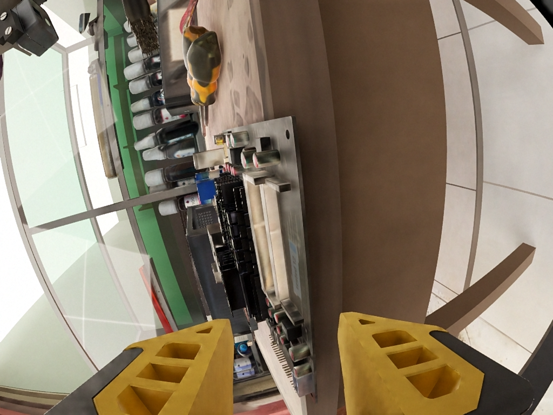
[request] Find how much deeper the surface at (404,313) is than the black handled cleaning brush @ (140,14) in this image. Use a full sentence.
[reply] The extra depth of the surface at (404,313) over the black handled cleaning brush @ (140,14) is 129 millimetres.
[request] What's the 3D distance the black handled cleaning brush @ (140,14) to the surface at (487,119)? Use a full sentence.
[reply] A straight line from the black handled cleaning brush @ (140,14) to the surface at (487,119) would be 729 millimetres long.
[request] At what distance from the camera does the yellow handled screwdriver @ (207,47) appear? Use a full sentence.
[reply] The yellow handled screwdriver @ (207,47) is at a depth of 172 millimetres.
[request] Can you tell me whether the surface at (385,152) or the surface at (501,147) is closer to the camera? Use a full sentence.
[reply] For the surface at (385,152) versus the surface at (501,147), closer to the camera is the surface at (385,152).
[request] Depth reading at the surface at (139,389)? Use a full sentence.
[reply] The picture puts the surface at (139,389) at a depth of 41 millimetres.
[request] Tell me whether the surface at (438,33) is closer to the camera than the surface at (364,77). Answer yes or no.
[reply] no
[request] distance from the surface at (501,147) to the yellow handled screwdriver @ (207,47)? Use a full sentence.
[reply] Going straight from the surface at (501,147) to the yellow handled screwdriver @ (207,47) covers 676 millimetres.
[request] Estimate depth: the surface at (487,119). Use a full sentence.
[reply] The surface at (487,119) lies at roughly 491 millimetres from the camera.
